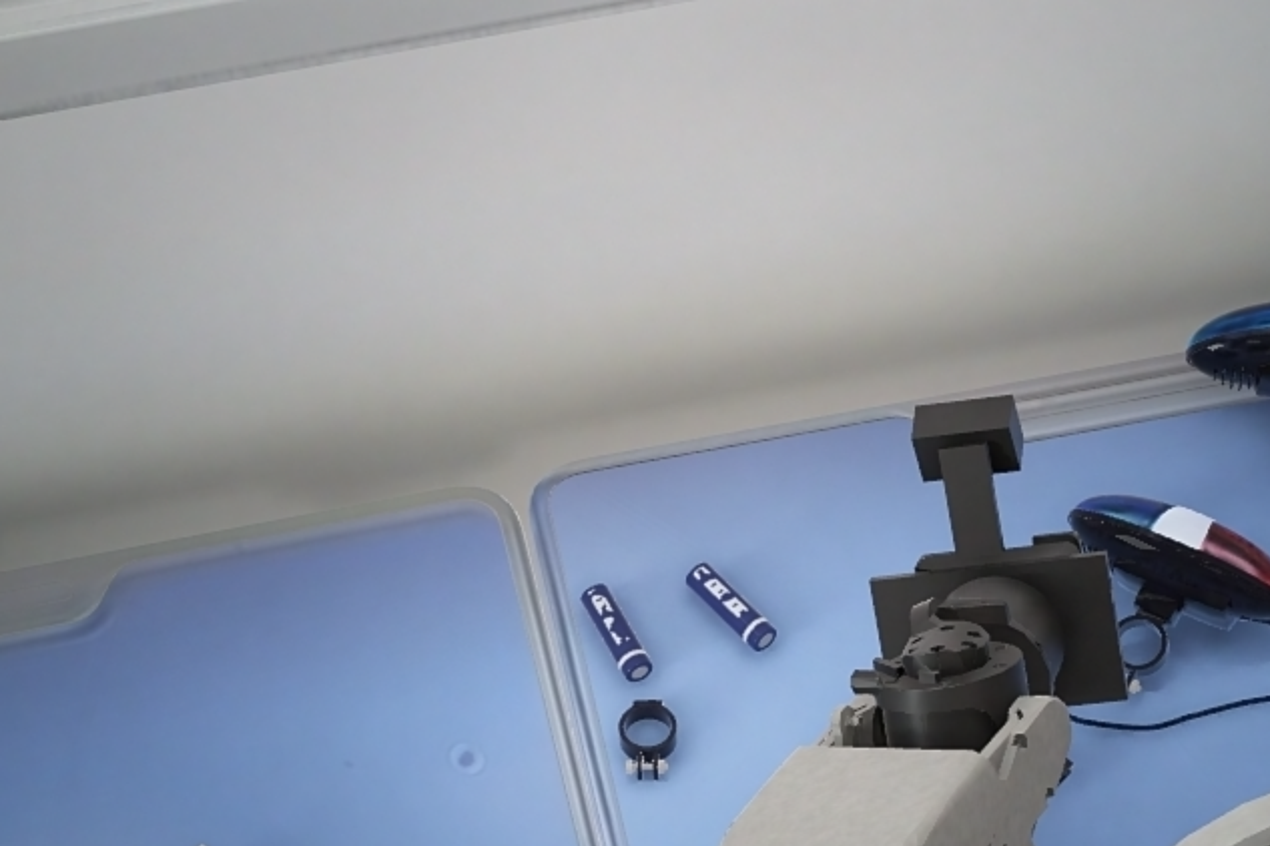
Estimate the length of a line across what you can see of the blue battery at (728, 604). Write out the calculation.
Actual size: about 5.1 cm
Edges: (692, 569), (770, 644)
Size in pixels = sqrt((770 - 692)^2 + (644 - 569)^2) = 108 px
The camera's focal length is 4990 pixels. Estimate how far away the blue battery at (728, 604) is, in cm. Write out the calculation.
Distance = focal length * actual size / size in pixels = 4990 * 5.1 / 108 = 235.6 cm
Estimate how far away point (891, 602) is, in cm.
212.4
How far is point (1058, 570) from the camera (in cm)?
210.7
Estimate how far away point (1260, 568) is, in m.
2.226
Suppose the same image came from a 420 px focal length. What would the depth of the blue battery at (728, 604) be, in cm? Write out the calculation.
Distance = focal length * actual size / size in pixels = 420 * 5.1 / 108 = 19.8 cm
